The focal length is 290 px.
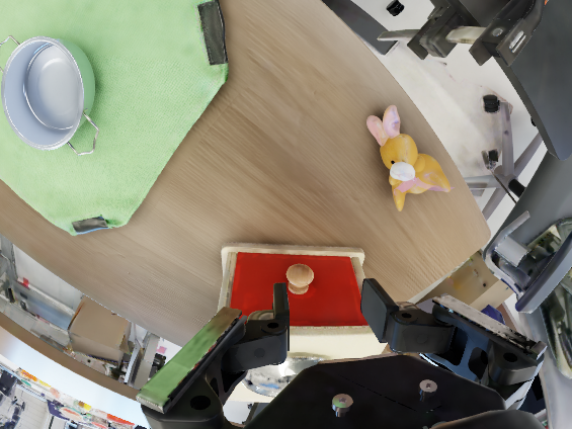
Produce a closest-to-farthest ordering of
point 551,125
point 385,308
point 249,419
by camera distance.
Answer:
1. point 385,308
2. point 551,125
3. point 249,419

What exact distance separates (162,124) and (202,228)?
4.31 inches

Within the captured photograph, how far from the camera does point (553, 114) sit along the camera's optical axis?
0.178 metres

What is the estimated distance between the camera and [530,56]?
0.502ft

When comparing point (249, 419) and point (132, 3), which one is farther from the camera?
point (249, 419)

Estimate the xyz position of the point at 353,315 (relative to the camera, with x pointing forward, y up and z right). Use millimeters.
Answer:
(228, -83, 57)

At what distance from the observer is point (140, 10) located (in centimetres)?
16.3

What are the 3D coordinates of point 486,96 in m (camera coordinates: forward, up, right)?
(0.846, 0.445, 0.746)

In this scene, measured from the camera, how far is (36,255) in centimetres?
29.6

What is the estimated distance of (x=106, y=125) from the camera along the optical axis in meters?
0.212

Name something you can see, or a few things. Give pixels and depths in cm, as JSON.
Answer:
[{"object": "silver pot", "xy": [32, 90], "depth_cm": 17.9}, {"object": "orange plush toy", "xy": [411, 178], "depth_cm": 20.7}]

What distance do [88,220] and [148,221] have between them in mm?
69

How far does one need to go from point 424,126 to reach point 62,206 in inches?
14.63

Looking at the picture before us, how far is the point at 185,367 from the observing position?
0.076 meters

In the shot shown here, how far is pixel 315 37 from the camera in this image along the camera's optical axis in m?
0.188

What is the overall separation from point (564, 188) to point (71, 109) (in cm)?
102.9

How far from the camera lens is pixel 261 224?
0.914 ft

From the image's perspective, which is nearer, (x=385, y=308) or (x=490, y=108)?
(x=385, y=308)
